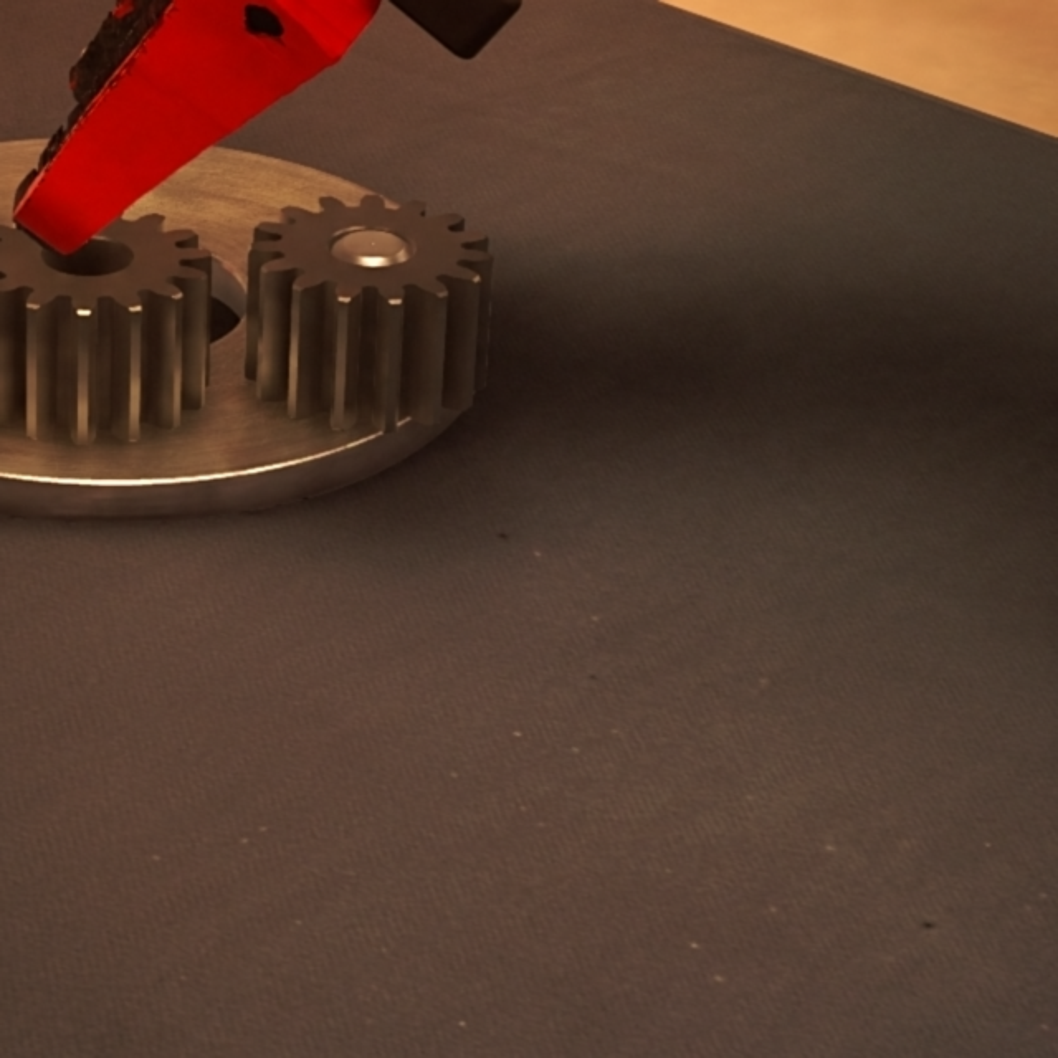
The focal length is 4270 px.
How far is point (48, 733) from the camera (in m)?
0.657
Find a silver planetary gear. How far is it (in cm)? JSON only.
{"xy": [430, 328], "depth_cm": 72.5}
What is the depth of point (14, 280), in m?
0.716
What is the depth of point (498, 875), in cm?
63.1
